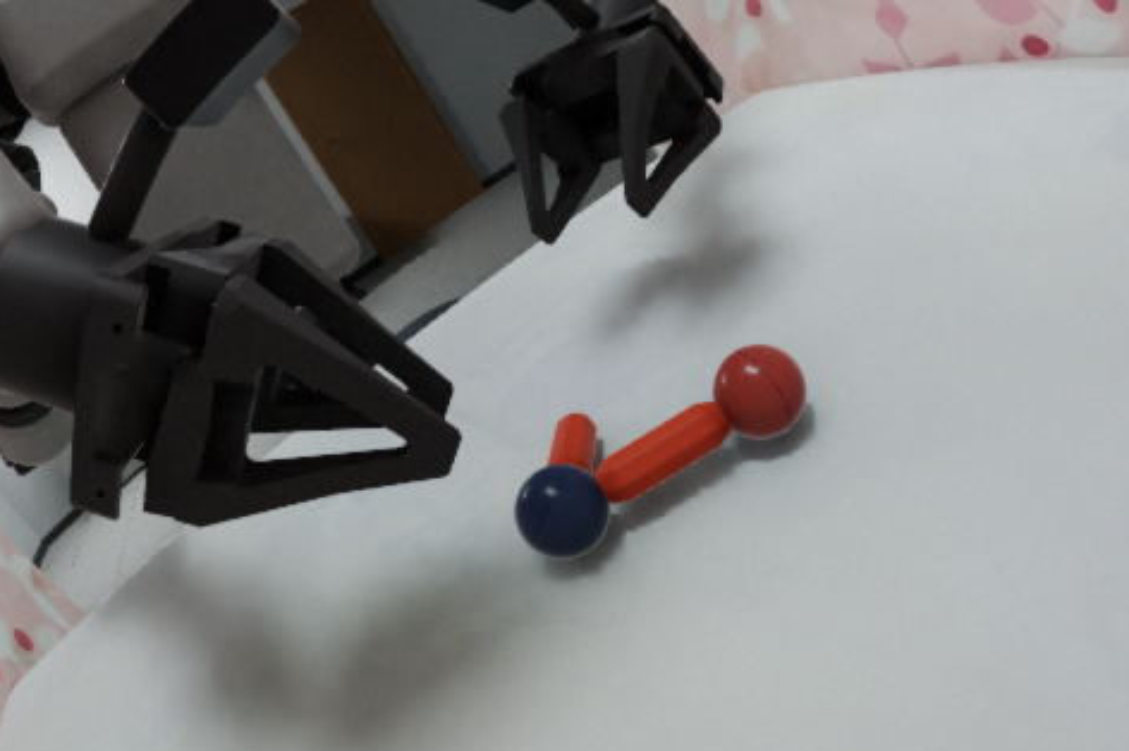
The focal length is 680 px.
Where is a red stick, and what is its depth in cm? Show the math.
Pixel: (647, 450)
Endpoints: (601, 490), (724, 414)
Apparent size = √((724 - 601)² + (490 - 414)²) = 145 px
True size ≈ 5.1 cm
Distance from the camera = focal length · true size / apparent size = 680 · 5.1 / 145 = 23.9 cm
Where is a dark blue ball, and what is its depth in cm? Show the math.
Pixel: (560, 513)
Endpoints: (562, 463), (562, 559)
Apparent size = 559 - 463 = 96 px
True size ≈ 3.3 cm
Distance from the camera = focal length · true size / apparent size = 680 · 3.3 / 96 = 23.4 cm
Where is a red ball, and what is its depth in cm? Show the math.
Pixel: (752, 395)
Endpoints: (736, 351), (786, 430)
Apparent size = √((786 - 736)² + (430 - 351)²) = 93 px
True size ≈ 3.3 cm
Distance from the camera = focal length · true size / apparent size = 680 · 3.3 / 93 = 24.1 cm
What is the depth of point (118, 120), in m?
0.450
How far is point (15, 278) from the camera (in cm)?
14.1
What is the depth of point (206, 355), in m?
0.146
